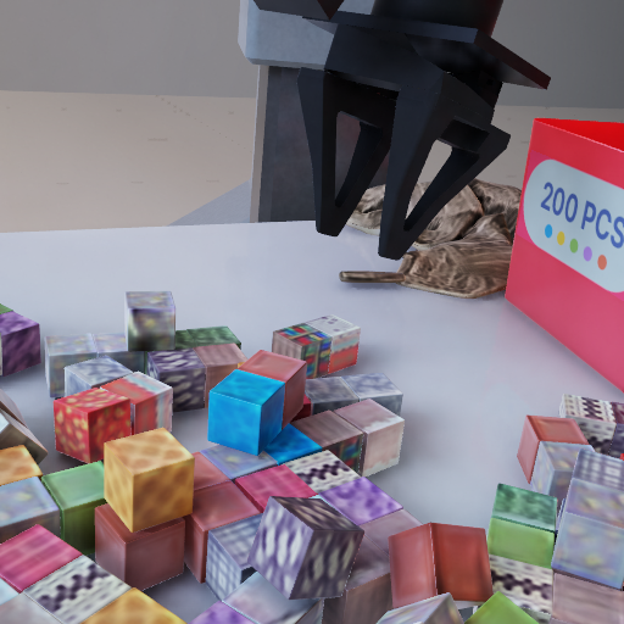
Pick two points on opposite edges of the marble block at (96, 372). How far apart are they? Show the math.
Physical size ≈ 2.4 cm
Endpoints: (64, 382), (124, 365)
Size in the image = √((124 − 64)² + (382 − 365)²) = 62 px
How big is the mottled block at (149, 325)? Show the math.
Physical size ≈ 2.7 cm
Endpoints: (149, 291), (149, 350)
Size in the image = 350 − 291 = 59 px
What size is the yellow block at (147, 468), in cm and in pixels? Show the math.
Physical size ≈ 2.8 cm
Endpoints: (138, 433), (161, 523)
Size in the image = √((161 − 138)² + (523 − 433)²) = 93 px
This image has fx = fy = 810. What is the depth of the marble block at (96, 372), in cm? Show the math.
Distance = focal length × physical size ÷ size in the image = 810 × 2.4 ÷ 62 = 31.4 cm
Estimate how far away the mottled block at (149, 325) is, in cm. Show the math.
Distance = focal length × physical size ÷ size in the image = 810 × 2.7 ÷ 59 = 37.1 cm
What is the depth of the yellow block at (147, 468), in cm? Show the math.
Distance = focal length × physical size ÷ size in the image = 810 × 2.8 ÷ 93 = 24.4 cm
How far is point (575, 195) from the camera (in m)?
0.428
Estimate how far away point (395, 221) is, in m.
0.372
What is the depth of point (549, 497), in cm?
27.4
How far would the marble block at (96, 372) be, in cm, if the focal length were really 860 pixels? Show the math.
Distance = focal length × physical size ÷ size in the image = 860 × 2.4 ÷ 62 = 33.3 cm
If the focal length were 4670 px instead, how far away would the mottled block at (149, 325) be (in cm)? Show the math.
Distance = focal length × physical size ÷ size in the image = 4670 × 2.7 ÷ 59 = 213.7 cm
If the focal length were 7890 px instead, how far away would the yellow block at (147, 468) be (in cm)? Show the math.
Distance = focal length × physical size ÷ size in the image = 7890 × 2.8 ÷ 93 = 237.5 cm
